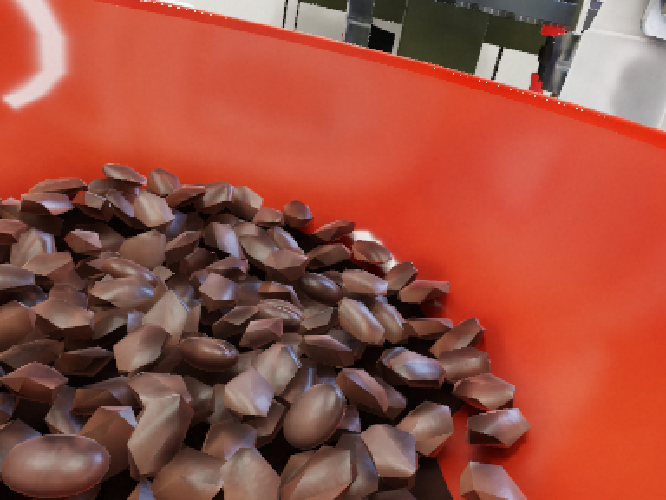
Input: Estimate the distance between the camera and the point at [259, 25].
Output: Around 133 millimeters
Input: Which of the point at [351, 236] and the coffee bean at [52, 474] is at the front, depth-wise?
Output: The coffee bean at [52, 474]
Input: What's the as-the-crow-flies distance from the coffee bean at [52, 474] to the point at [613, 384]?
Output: Around 72 millimeters
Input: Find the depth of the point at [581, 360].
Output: Around 83 millimeters
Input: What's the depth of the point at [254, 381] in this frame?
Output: Around 78 millimeters
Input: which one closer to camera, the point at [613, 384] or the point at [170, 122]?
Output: The point at [613, 384]
